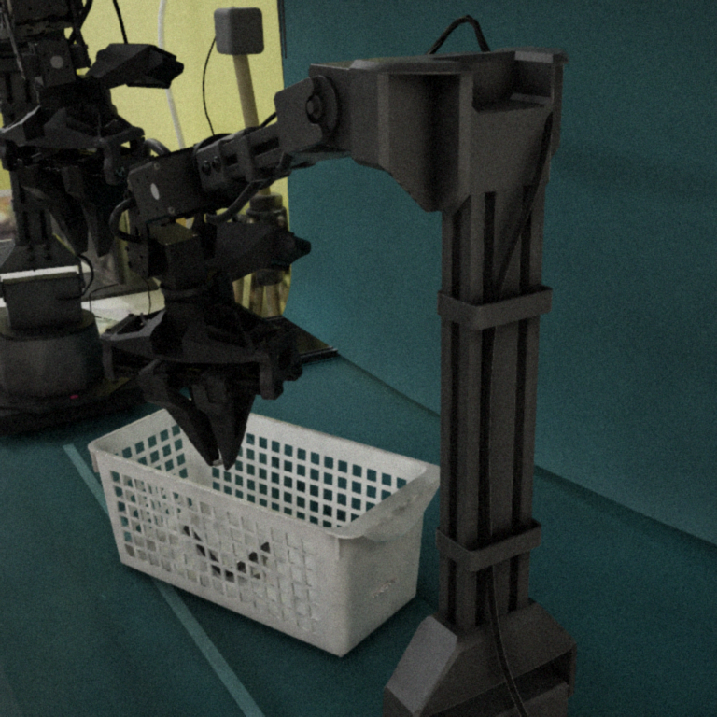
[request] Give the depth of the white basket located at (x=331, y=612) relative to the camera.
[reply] 0.819 meters
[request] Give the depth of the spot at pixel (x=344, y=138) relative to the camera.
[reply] 0.444 meters
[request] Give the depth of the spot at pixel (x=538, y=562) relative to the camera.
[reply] 0.971 meters
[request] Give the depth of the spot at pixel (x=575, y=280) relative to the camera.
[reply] 1.033 meters
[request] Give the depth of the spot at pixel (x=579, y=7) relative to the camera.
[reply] 0.954 meters
